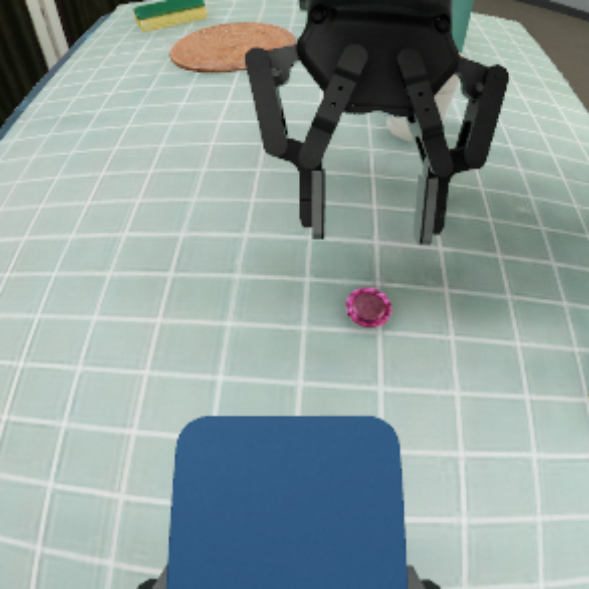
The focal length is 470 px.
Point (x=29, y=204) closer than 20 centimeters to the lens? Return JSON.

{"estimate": false}

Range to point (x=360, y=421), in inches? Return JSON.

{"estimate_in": 4.9}

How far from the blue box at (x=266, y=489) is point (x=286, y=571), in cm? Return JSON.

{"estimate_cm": 2.2}

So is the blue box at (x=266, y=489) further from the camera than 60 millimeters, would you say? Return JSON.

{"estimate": true}

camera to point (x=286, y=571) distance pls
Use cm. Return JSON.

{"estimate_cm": 10.2}

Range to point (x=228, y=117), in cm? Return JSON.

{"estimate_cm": 44.8}

